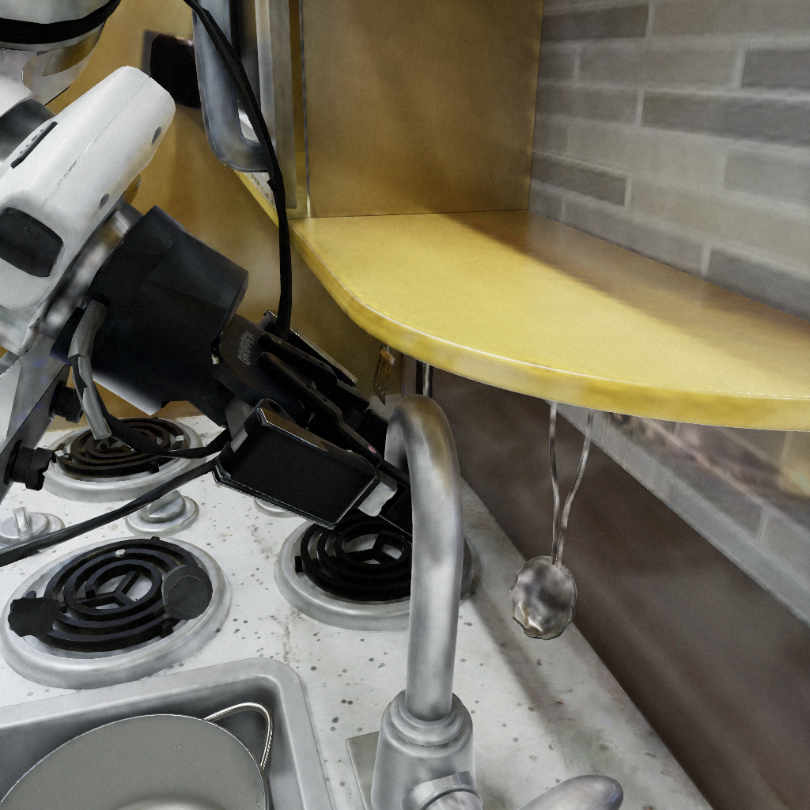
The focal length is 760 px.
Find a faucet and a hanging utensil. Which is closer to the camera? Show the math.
Faucet: at (413, 452), depth ≈ 28.6 cm
Hanging utensil: at (548, 593), depth ≈ 37.8 cm
Depths: 28.6 < 37.8
Closer to the camera: faucet
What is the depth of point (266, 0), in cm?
34.3
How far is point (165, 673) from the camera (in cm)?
43.0
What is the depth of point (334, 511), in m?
0.302
